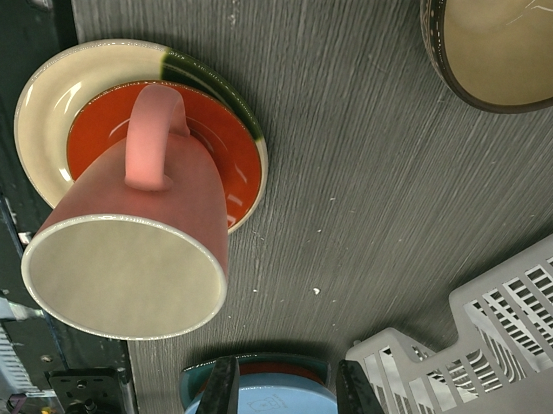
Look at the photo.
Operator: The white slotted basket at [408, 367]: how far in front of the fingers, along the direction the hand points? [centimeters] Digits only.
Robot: 15.7
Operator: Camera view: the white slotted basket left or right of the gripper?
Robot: right
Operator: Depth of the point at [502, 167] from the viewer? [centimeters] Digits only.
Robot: 26.3
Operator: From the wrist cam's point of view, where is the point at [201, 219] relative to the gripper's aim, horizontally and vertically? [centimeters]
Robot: 3.6 to the left and 4.4 up
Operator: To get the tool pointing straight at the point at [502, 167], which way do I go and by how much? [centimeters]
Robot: 17.5 to the right and 3.3 up
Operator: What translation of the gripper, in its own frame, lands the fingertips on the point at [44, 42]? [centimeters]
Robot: 13.1 to the left, 11.8 up and 11.6 forward
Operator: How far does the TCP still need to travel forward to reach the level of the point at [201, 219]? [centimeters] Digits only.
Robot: 4.4
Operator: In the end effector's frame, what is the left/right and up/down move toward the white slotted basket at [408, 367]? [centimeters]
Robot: 12.4 to the right and 16.3 down
